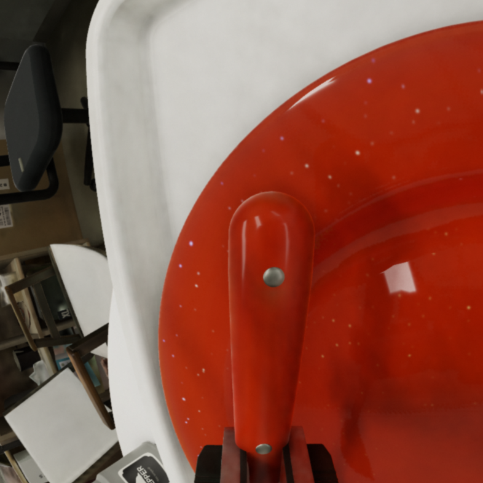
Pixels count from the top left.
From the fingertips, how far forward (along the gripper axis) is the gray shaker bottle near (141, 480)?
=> approximately 82 mm
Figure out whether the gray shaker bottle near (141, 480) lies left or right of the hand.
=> left
